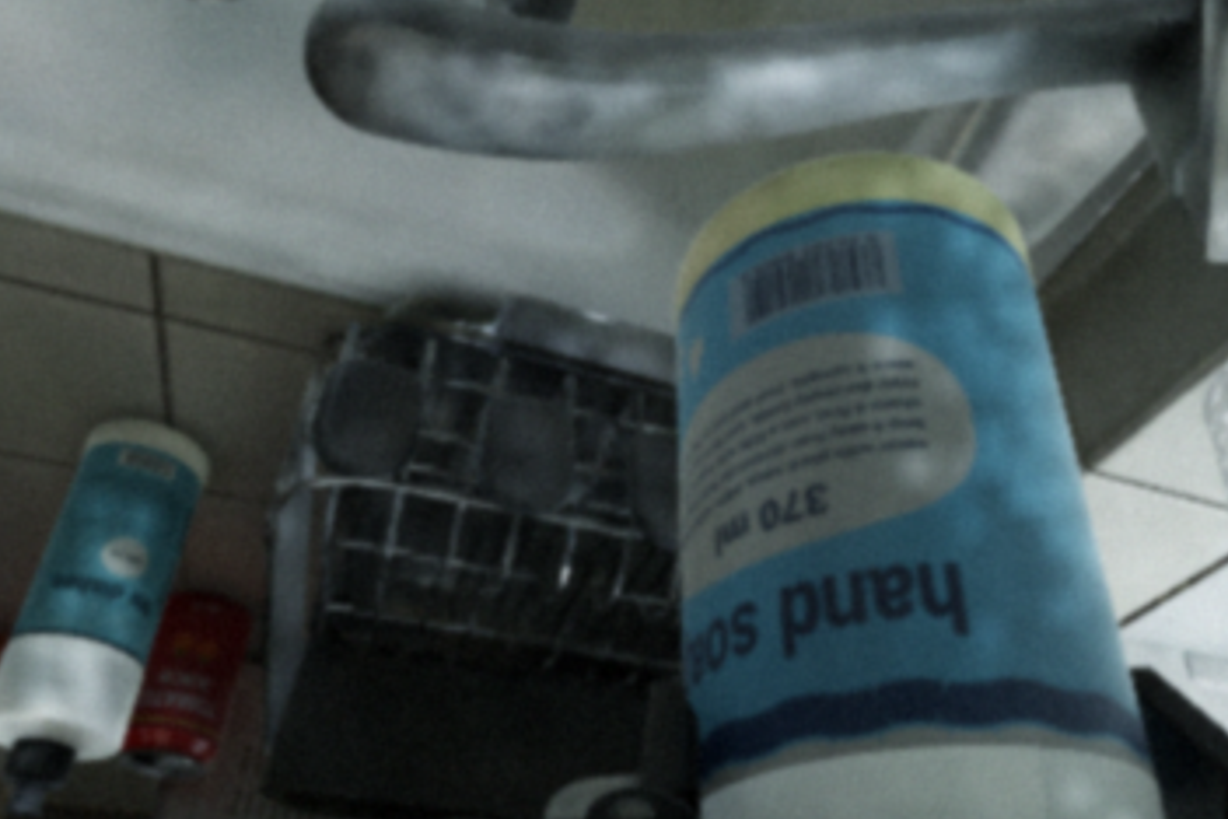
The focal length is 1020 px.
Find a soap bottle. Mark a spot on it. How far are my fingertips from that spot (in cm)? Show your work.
Where the fingertips would meet: at (885, 720), depth ≈ 16.6 cm
Soap bottle: at (120, 516), depth ≈ 52.8 cm
Ahead = object depth - fingertip depth = 52.8 - 16.6 = 36.2 cm
Right of the fingertips ≈ -32.3 cm
Down from the fingertips ≈ -4.1 cm
Distance = sqrt(ahead^2 + right^2 + down^2) = sqrt(36.2^2 + (-32.3)^2 + (-4.1)^2) = 48.7 cm
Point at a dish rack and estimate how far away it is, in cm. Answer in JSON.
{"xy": [372, 446], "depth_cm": 37.3}
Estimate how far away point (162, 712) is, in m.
0.673
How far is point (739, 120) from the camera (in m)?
0.220
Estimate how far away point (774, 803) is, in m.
0.124
